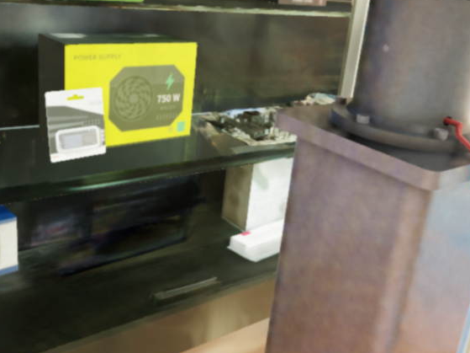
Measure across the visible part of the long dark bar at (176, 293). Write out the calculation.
Physical size ≈ 13.7 cm
Edge pixels: (151, 301), (221, 281)
Apparent size = sqrt((221 - 151)^2 + (301 - 281)^2) = 73 px
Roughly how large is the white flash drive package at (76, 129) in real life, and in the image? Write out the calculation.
Physical size ≈ 11.0 cm
Edge pixels: (73, 89), (79, 157)
Apparent size = sqrt((79 - 73)^2 + (157 - 89)^2) = 68 px
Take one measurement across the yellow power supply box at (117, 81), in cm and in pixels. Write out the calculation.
Physical size ≈ 19.5 cm
Edge pixels: (117, 33), (118, 146)
Apparent size = sqrt((118 - 117)^2 + (146 - 33)^2) = 113 px
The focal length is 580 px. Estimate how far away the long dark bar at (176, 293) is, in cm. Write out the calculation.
Depth = focal length * physical size / apparent size = 580 * 13.7 / 73 = 108.8 cm
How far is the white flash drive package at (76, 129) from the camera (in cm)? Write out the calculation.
Depth = focal length * physical size / apparent size = 580 * 11.0 / 68 = 93.8 cm
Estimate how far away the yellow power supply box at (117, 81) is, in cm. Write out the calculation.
Depth = focal length * physical size / apparent size = 580 * 19.5 / 113 = 100.1 cm
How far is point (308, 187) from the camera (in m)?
0.511
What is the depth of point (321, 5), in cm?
117.4
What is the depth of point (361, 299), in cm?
48.0
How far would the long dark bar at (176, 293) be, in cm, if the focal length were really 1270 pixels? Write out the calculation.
Depth = focal length * physical size / apparent size = 1270 * 13.7 / 73 = 238.3 cm
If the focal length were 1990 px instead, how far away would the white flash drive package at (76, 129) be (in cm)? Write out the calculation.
Depth = focal length * physical size / apparent size = 1990 * 11.0 / 68 = 321.9 cm
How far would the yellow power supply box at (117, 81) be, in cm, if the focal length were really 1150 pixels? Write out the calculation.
Depth = focal length * physical size / apparent size = 1150 * 19.5 / 113 = 198.5 cm
